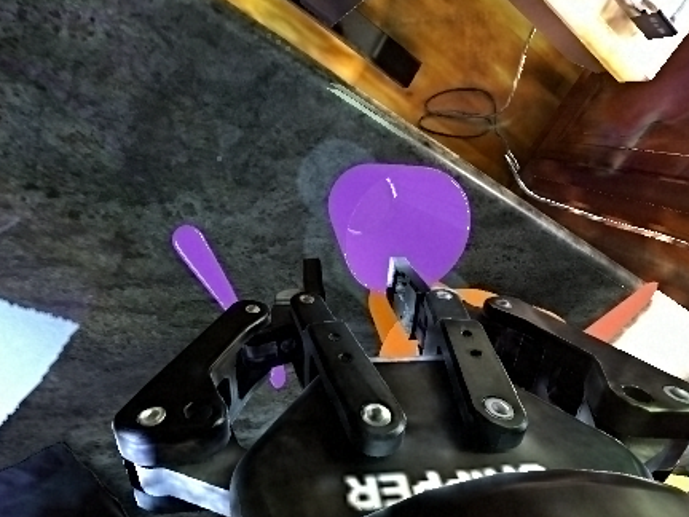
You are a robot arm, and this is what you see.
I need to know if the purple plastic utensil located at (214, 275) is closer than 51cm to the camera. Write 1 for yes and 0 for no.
1
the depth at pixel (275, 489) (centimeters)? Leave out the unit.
6.1
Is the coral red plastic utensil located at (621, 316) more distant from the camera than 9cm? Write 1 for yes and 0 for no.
1
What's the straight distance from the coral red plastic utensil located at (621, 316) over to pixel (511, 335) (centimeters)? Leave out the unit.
11.5
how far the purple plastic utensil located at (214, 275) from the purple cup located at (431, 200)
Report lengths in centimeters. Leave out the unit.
16.7
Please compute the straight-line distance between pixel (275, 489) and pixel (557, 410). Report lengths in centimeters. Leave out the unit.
6.6
